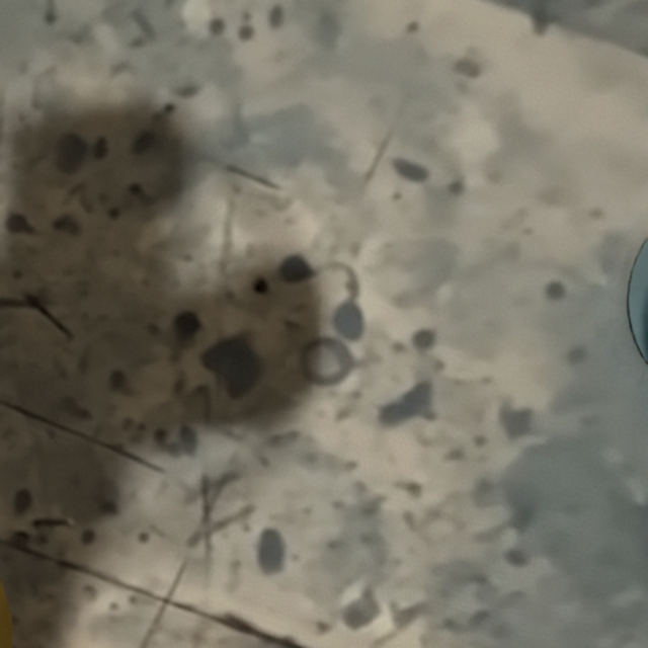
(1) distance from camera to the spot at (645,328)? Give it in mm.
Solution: Approximately 351 millimetres.
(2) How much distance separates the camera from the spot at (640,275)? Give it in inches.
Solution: Approximately 13.8 inches.
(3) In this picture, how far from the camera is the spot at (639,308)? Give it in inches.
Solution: Approximately 13.8 inches.
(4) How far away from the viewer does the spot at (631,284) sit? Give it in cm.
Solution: Approximately 35.0 centimetres.
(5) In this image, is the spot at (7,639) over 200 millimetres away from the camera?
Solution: Nope.
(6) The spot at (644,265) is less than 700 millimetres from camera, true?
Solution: Yep.
